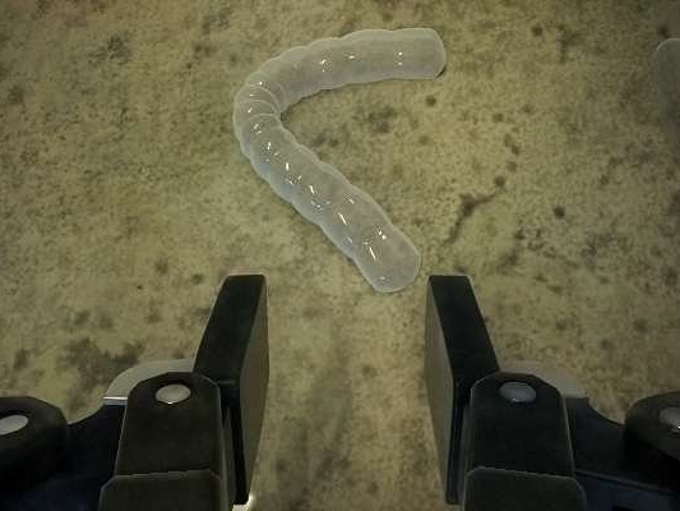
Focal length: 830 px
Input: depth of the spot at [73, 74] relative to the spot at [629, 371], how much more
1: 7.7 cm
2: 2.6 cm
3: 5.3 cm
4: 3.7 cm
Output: 4: 3.7 cm
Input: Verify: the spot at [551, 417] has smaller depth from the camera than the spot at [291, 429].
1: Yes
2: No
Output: 1: Yes
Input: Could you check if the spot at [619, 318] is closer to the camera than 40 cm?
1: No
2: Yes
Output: 2: Yes
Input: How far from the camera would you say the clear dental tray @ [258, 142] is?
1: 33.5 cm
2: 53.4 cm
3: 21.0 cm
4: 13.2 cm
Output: 3: 21.0 cm
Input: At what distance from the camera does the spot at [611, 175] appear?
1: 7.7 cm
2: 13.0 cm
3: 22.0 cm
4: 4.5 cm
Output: 3: 22.0 cm
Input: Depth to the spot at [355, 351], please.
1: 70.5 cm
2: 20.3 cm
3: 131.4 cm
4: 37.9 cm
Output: 2: 20.3 cm
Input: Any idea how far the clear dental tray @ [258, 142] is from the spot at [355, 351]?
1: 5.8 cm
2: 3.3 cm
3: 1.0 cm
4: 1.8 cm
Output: 1: 5.8 cm
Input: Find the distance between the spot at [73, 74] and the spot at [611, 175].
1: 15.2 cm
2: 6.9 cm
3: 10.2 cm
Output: 1: 15.2 cm
